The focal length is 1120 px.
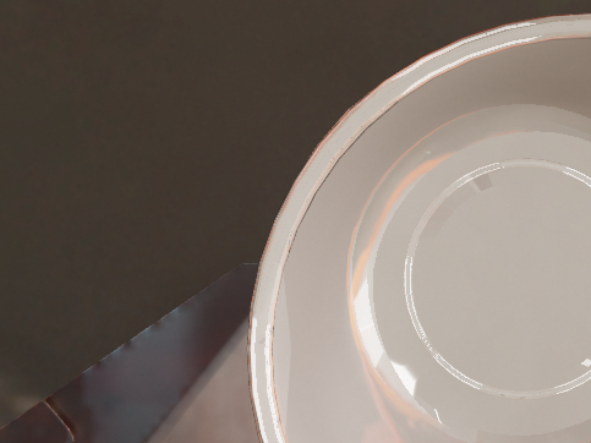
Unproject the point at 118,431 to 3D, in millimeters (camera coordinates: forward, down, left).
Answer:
(75, 14, 11)

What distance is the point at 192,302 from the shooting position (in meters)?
0.100

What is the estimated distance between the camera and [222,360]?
87mm

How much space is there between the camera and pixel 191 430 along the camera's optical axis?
0.262ft

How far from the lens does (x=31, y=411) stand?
0.079m

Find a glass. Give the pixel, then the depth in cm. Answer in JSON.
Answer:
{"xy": [551, 349], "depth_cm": 13.5}

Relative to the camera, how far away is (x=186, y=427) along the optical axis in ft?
0.259

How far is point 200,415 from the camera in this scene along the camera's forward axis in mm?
82

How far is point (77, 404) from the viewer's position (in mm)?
80

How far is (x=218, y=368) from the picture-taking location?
86mm
